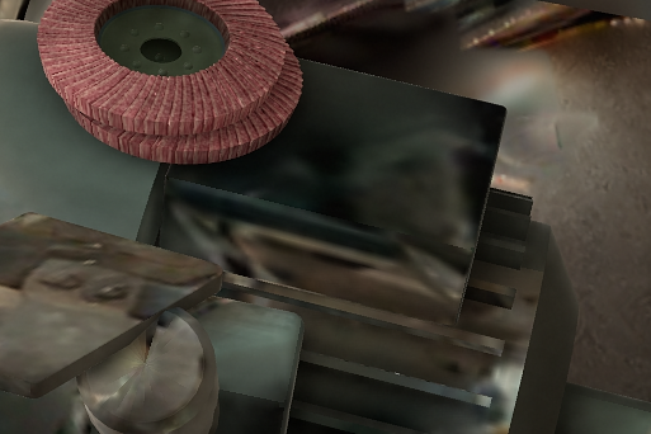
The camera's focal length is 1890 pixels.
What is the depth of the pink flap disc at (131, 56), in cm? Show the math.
Real span ≈ 10.0 cm
Opposite edges: (40, 56), (283, 56)
Apparent span = 283 - 40 = 243 px
Distance from the camera = focal length · real span / apparent span = 1890 · 10.0 / 243 = 77.8 cm
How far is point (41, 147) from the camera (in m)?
0.76
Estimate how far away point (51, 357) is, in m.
0.65
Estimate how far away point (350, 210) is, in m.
0.75
